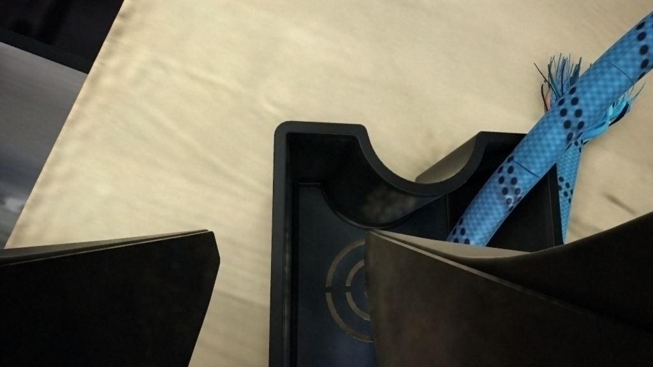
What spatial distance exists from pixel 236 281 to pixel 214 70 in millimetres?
94

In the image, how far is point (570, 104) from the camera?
12.0 centimetres

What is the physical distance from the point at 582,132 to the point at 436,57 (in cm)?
9.4

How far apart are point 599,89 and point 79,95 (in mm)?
191

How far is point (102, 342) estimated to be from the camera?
0.053m

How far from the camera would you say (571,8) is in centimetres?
21.8

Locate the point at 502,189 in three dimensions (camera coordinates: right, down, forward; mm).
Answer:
(57, 2, 130)

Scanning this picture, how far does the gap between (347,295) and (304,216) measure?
40 mm

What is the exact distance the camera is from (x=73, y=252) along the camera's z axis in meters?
0.048

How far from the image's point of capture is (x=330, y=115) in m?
0.186

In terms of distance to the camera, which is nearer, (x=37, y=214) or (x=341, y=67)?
(x=37, y=214)

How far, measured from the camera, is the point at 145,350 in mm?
65

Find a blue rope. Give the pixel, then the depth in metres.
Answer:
(583, 109), 0.118 metres

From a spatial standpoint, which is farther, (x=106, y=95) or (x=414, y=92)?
(x=414, y=92)

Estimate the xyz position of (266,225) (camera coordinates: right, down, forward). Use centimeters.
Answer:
(-2.6, 1.9, 17.4)

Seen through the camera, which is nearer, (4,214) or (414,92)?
(414,92)

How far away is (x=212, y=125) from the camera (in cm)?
17.6

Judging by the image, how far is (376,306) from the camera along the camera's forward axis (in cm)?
8.3
